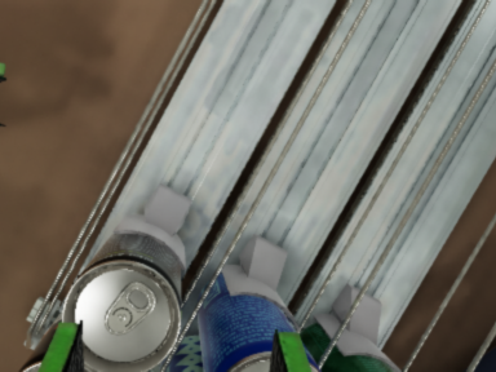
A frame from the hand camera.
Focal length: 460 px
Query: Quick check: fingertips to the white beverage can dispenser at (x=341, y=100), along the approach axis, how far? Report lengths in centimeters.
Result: Roughly 17.9 centimeters
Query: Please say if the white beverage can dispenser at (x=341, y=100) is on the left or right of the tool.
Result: Right
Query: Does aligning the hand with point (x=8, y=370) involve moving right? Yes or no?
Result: No
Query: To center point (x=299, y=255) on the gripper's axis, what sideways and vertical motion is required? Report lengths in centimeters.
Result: 8.2 centimeters right; 4.3 centimeters down
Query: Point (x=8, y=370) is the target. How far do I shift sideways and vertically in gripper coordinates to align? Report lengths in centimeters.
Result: 12.7 centimeters left; 13.0 centimeters down
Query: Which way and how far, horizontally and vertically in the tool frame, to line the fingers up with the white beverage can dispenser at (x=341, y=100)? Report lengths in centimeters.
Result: 10.9 centimeters right; 6.1 centimeters up
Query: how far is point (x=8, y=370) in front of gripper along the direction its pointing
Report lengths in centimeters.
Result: Roughly 13.9 centimeters
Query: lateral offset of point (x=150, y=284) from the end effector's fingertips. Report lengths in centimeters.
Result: 1.3 centimeters left
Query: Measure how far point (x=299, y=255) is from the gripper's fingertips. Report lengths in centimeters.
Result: Roughly 17.9 centimeters
